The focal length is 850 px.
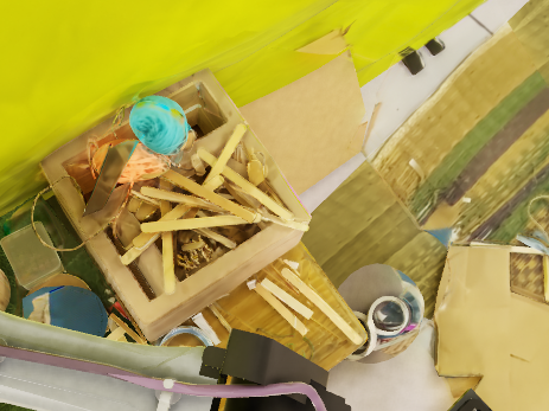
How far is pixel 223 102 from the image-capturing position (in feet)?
2.795

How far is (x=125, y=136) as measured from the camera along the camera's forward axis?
0.858 metres

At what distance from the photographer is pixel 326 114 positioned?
1.163 meters

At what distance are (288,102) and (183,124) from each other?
1.093 ft

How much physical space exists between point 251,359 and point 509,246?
0.822 metres

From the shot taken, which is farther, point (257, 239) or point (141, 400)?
point (257, 239)

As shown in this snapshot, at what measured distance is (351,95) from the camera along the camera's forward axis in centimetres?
117.2

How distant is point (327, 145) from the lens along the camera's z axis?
3.922 feet

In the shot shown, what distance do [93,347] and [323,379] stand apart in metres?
0.151

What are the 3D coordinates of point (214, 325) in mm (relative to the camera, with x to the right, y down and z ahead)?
(-63, 124, 884)

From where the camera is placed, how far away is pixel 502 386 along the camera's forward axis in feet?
3.723

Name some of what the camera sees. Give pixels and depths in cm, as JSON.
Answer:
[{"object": "craft stick", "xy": [250, 187], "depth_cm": 82.6}, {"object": "blue yarn ball", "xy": [148, 123], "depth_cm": 78.1}, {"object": "flat strip", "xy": [115, 158], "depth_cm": 79.4}]

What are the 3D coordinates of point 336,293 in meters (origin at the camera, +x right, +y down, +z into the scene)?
(0.066, 0.094, 0.906)

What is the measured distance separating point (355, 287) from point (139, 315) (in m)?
0.357

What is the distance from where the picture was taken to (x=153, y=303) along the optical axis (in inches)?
30.93

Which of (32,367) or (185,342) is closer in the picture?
(32,367)

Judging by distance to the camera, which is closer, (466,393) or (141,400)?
(141,400)

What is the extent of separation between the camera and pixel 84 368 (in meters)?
0.460
